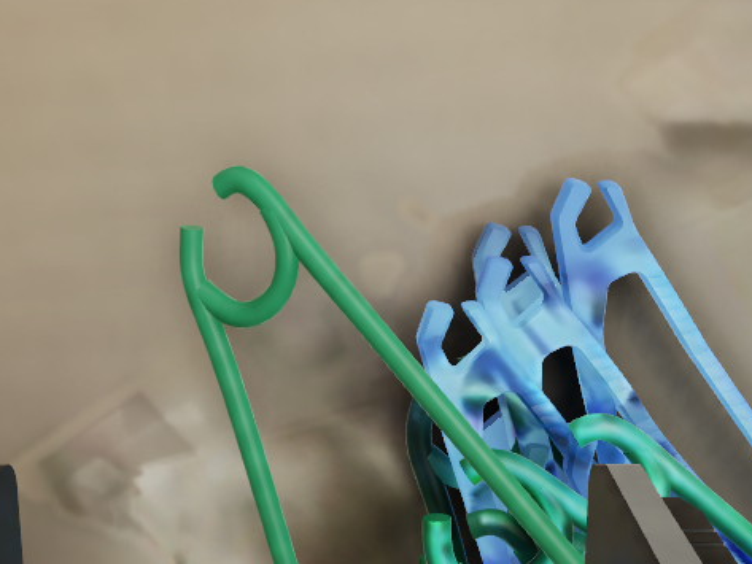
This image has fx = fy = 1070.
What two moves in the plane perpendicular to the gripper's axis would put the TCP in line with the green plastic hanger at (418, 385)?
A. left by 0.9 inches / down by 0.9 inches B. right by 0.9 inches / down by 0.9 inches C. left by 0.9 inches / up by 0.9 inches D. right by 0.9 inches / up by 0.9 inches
B

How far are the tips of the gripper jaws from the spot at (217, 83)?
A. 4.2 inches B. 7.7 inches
B

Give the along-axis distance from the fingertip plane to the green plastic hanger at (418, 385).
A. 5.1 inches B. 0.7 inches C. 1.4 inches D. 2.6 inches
A

